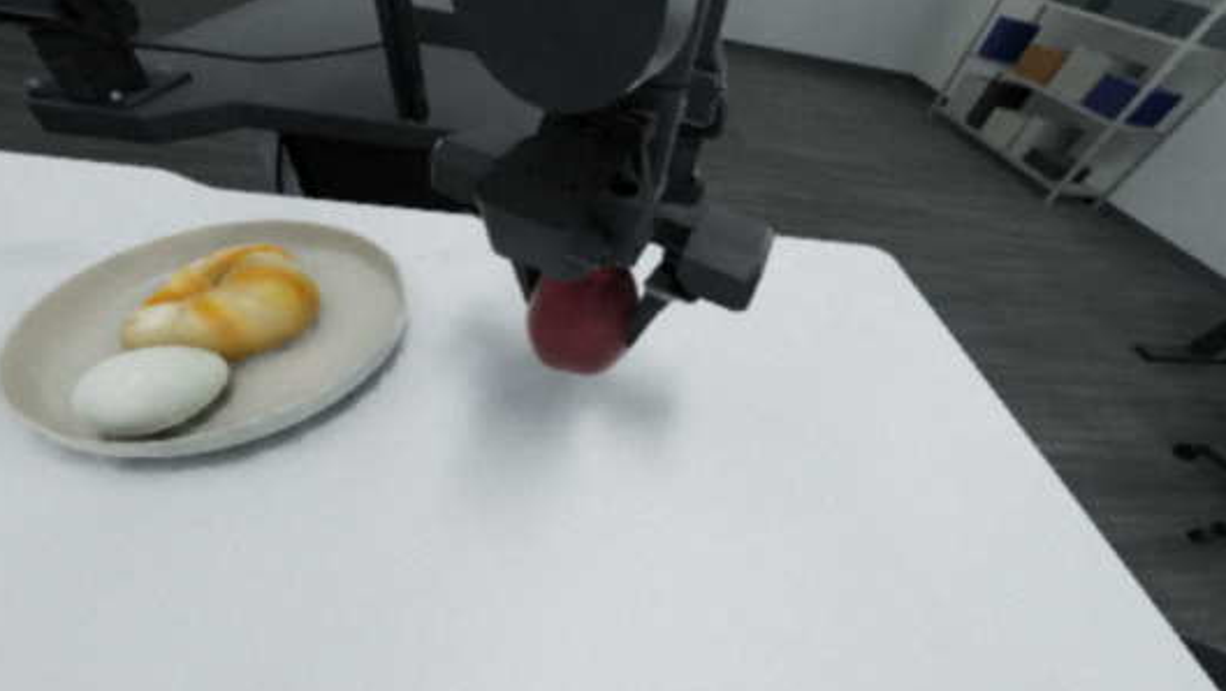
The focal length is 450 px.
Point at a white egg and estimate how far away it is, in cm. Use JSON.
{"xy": [126, 402], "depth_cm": 23.8}
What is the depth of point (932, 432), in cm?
38.5
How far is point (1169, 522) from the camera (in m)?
1.294
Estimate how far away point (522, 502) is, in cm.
28.2
